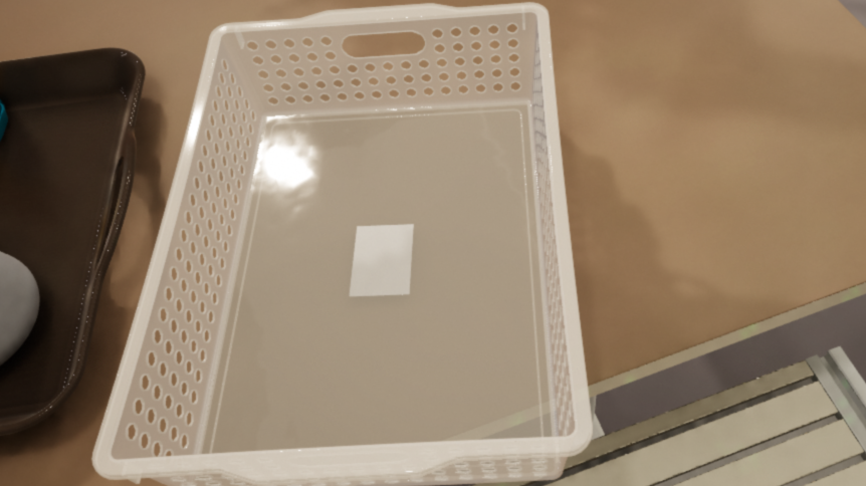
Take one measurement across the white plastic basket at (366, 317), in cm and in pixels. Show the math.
Physical span ≈ 21.2 cm
Edge pixels: (151, 257), (570, 237)
Span in the image = √((570 - 151)² + (257 - 237)²) = 419 px
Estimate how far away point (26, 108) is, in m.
0.568
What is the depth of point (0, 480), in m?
0.409
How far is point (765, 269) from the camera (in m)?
0.461
